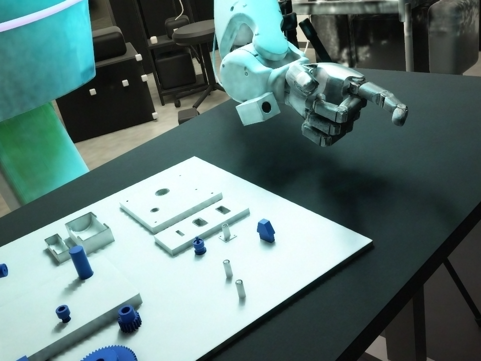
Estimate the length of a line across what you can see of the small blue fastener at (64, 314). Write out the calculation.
Actual size ≈ 1.8 cm
Edges: (60, 306), (68, 322)
Apparent size = √((68 - 60)² + (322 - 306)²) = 18 px
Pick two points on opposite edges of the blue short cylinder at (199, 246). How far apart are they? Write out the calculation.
Actual size ≈ 2.4 cm
Edges: (197, 236), (201, 255)
Apparent size = √((201 - 197)² + (255 - 236)²) = 19 px
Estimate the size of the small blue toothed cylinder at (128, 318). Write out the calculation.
Actual size ≈ 2.6 cm
Edges: (124, 306), (133, 330)
Apparent size = √((133 - 124)² + (330 - 306)²) = 26 px
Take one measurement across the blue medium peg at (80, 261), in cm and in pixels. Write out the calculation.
Actual size ≈ 3.9 cm
Edges: (74, 246), (87, 278)
Apparent size = √((87 - 74)² + (278 - 246)²) = 35 px
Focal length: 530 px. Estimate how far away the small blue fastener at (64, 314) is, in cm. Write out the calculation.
Distance = focal length · actual size / apparent size = 530 · 1.8 / 18 = 53.0 cm
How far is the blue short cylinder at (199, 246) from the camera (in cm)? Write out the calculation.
Distance = focal length · actual size / apparent size = 530 · 2.4 / 19 = 66.9 cm
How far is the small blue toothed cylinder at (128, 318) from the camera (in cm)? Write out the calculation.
Distance = focal length · actual size / apparent size = 530 · 2.6 / 26 = 53.0 cm
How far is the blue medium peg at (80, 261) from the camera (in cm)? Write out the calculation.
Distance = focal length · actual size / apparent size = 530 · 3.9 / 35 = 59.1 cm
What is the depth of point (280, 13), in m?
0.79
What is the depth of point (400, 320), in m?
1.23
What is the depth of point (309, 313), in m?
0.51
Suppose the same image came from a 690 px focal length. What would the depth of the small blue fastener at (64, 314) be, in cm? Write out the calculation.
Distance = focal length · actual size / apparent size = 690 · 1.8 / 18 = 69.0 cm
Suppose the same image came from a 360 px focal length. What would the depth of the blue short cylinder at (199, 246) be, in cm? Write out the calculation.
Distance = focal length · actual size / apparent size = 360 · 2.4 / 19 = 45.5 cm
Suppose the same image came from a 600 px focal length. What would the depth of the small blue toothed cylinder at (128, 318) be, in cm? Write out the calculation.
Distance = focal length · actual size / apparent size = 600 · 2.6 / 26 = 60.0 cm
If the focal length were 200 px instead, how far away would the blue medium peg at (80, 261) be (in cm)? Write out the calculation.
Distance = focal length · actual size / apparent size = 200 · 3.9 / 35 = 22.3 cm
